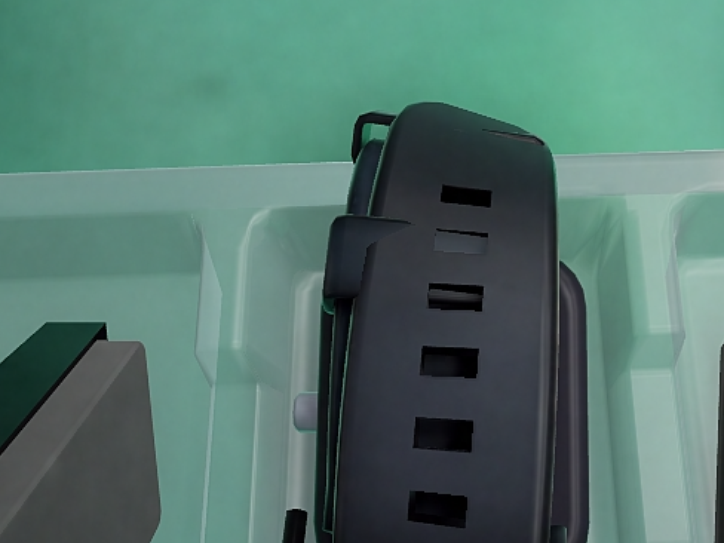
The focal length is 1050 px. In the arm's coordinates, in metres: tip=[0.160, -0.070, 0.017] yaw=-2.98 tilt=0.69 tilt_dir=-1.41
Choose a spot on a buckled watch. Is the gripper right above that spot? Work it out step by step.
Buckled watch: at (479, 479)
Going straight down, the gripper lands at: (446, 475)
Offset right in the picture ≈ 0.003 m
Offset up in the picture ≈ 0.000 m
Picture right, in the arm's axes = (cos(yaw), sin(yaw)) = (cos(-2.98), sin(-2.98)) = (-0.987, -0.161)
Picture up, in the arm's axes = (-sin(yaw), cos(yaw)) = (0.161, -0.987)
Move = offset right × picture right + offset up × picture up = 0.003 × (-0.987, -0.161) + 0.000 × (0.161, -0.987) = (-0.003, 0.000) m
Goal = tip + move = (0.160, -0.070) + (-0.003, 0.000) = (0.157, -0.070) m
Length of the move = √((-0.003)² + 0.000²) = 0.003 m
Lined up (within 0.02 m)? 0.003 < 0.02, so yes
